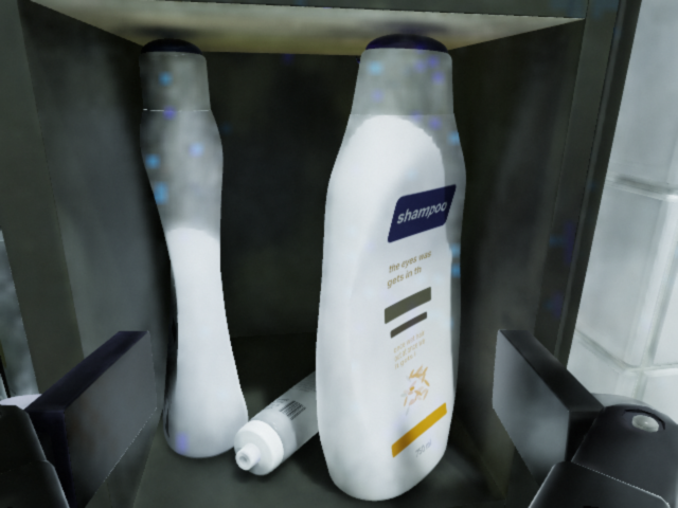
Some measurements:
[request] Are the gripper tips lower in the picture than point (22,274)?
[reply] Yes.
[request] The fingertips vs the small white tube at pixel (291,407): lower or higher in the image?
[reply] Higher.
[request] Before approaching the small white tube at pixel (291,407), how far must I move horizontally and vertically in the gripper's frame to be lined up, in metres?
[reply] 0.023m left, 0.095m down.
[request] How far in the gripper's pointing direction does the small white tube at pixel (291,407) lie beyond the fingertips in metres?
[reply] Roughly 0.123m.
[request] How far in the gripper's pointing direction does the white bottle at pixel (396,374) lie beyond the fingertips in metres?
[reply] Roughly 0.095m.
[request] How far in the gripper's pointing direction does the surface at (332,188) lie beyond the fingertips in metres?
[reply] Roughly 0.080m.
